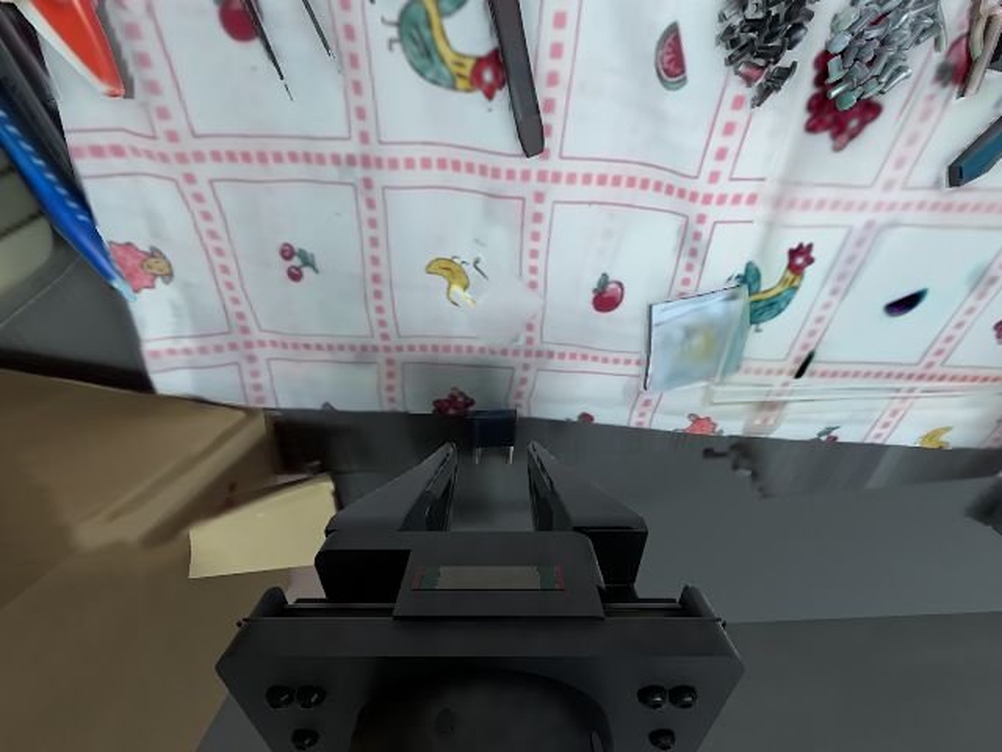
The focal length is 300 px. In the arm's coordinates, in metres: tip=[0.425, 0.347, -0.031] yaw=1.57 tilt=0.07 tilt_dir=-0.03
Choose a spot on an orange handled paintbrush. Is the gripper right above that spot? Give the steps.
Orange handled paintbrush: at (77, 39)
Where the gripper would land: (494, 433)
Gap right in the image: about -0.136 m
Gap up in the image: about 0.164 m
Image right, in the arm's axes = (cos(yaw), sin(yaw)) = (cos(1.57), sin(1.57)) = (0.001, 1.000)
Image up, in the arm's axes = (-sin(yaw), cos(yaw)) = (-1.000, 0.001)
Move = gap right * image right + gap up * image up = -0.136 * (0.001, 1.000) + 0.164 * (-1.000, 0.001) = (-0.164, -0.136) m
New position = tip + move = (0.425, 0.347) + (-0.164, -0.136) = (0.261, 0.211) m
Distance to move = sqrt((-0.164)^2 + (-0.136)^2) = 0.213 m
Lined up (within 0.02 m)? 0.213 >= 0.02, so no
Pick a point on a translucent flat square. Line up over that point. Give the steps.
Translucent flat square: at (686, 328)
Where the gripper would land: (494, 433)
Gap right in the image: about 0.097 m
Gap up in the image: about 0.062 m
Image right, in the arm's axes = (cos(yaw), sin(yaw)) = (cos(1.57), sin(1.57)) = (0.001, 1.000)
Image up, in the arm's axes = (-sin(yaw), cos(yaw)) = (-1.000, 0.001)
Move = gap right * image right + gap up * image up = 0.097 * (0.001, 1.000) + 0.062 * (-1.000, 0.001) = (-0.062, 0.097) m
New position = tip + move = (0.425, 0.347) + (-0.062, 0.097) = (0.363, 0.444) m
Distance to move = sqrt((-0.062)^2 + 0.097^2) = 0.115 m
Lined up before moving (within 0.02 m)? 0.115 >= 0.02, so no
